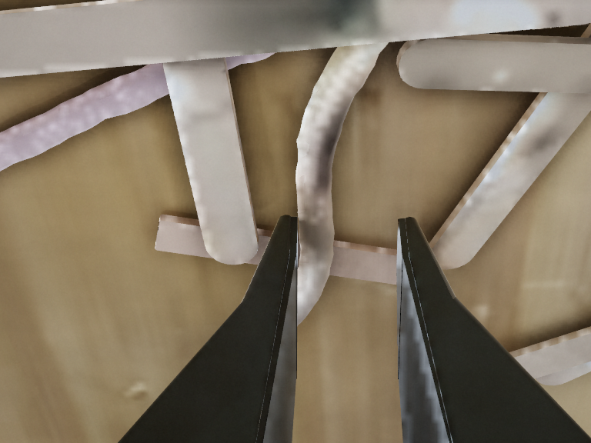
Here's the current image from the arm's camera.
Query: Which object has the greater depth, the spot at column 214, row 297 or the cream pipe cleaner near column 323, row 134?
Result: The spot at column 214, row 297, by depth.
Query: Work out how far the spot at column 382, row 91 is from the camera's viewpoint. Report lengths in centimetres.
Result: The camera is 15.9 centimetres from the spot at column 382, row 91.
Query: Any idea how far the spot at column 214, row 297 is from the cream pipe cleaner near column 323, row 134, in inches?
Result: Looks like 2.4 inches.
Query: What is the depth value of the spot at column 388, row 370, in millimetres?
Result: The depth is 213 millimetres.
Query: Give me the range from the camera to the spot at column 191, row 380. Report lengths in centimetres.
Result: 12.1 centimetres, roughly.
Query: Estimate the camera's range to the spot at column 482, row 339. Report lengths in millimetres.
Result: It's roughly 127 millimetres from the lens.
